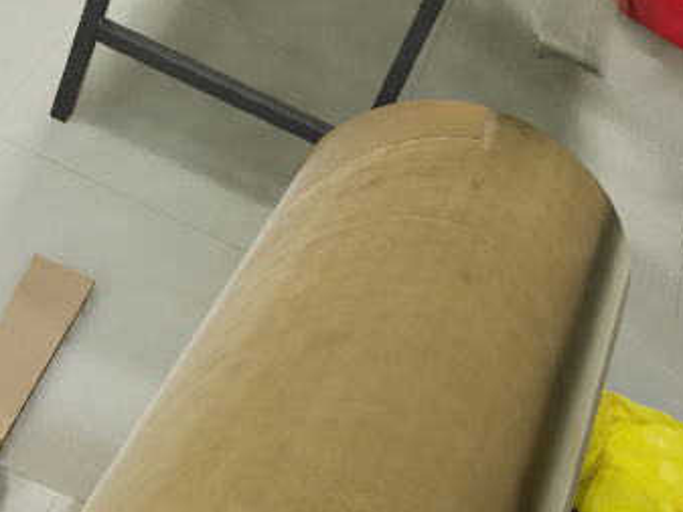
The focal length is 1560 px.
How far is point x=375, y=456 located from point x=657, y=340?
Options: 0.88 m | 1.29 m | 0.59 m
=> 1.29 m
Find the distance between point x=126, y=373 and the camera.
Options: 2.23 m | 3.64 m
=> 2.23 m
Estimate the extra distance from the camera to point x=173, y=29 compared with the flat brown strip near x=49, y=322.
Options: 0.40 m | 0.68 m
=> 0.68 m
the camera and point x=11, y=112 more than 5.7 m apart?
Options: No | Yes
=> No
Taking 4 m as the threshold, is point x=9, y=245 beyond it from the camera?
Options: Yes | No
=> No
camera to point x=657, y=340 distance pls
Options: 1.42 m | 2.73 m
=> 2.73 m
